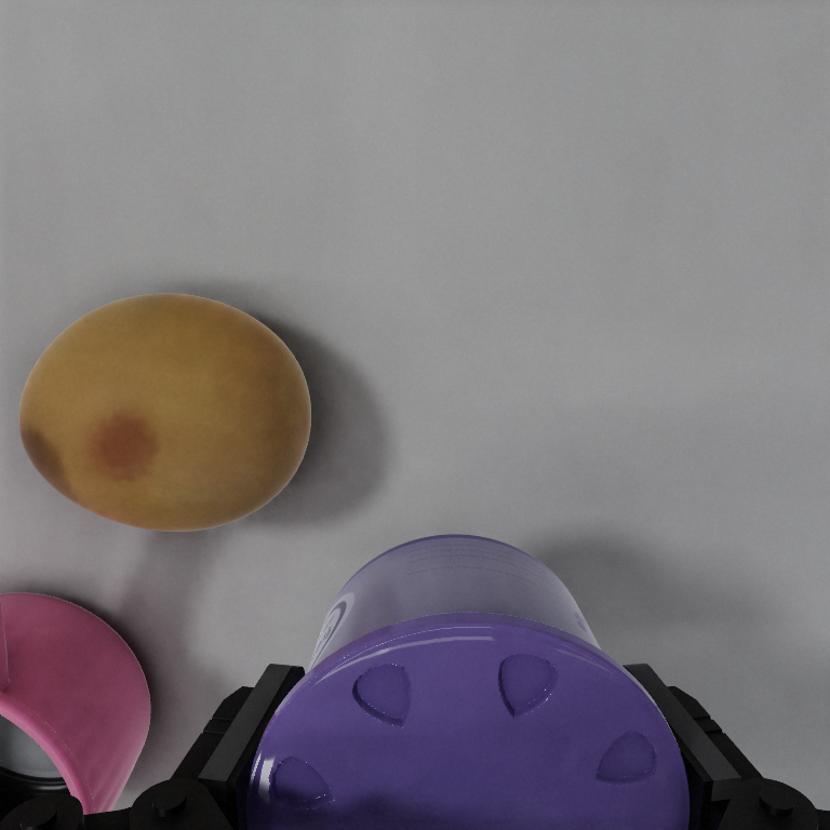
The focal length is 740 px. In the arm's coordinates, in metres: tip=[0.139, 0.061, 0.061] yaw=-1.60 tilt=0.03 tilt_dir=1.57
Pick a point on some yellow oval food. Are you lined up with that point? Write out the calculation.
Yellow oval food: at (136, 425)
Going straight down, the gripper lands at: (454, 655)
Error right in the picture ≈ -0.075 m
Error up in the picture ≈ 0.056 m
Picture right, in the arm's axes = (cos(yaw), sin(yaw)) = (cos(-1.60), sin(-1.60)) = (-0.029, -1.000)
Picture up, in the arm's axes = (-sin(yaw), cos(yaw)) = (1.000, -0.029)
Move = error right × picture right + error up × picture up = -0.075 × (-0.029, -1.000) + 0.056 × (1.000, -0.029) = (0.058, 0.073) m
Target = tip + move = (0.139, 0.061) + (0.058, 0.073) = (0.197, 0.134) m
Distance to move = √(0.058² + 0.073²) = 0.093 m
Lined up (within 0.02 m)? 0.093 ≥ 0.02, so no
